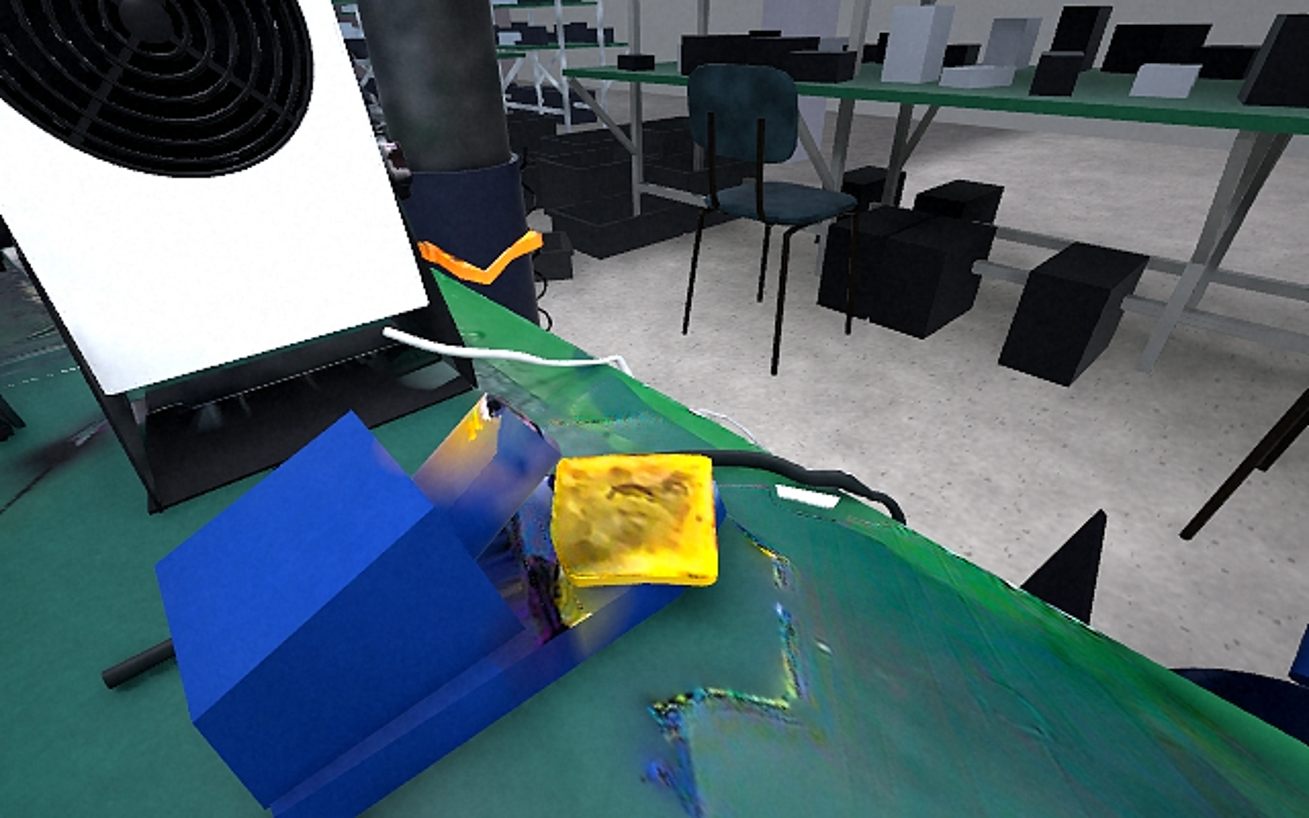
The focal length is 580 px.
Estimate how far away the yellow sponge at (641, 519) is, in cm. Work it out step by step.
Real span ≈ 6.0 cm
Edge pixels: (550, 521), (715, 518)
Span in the image = √((715 - 550)² + (521 - 518)²) = 165 px
Distance = focal length · real span / span in the image = 580 · 6.0 / 165 = 21.1 cm
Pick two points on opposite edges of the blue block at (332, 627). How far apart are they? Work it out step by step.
Real span ≈ 13.4 cm
Edge pixels: (192, 723), (556, 475)
Span in the image = √((556 - 192)² + (723 - 475)²) = 440 px
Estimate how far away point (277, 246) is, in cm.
26.5
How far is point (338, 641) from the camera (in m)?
0.134
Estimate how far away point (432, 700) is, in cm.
16.0
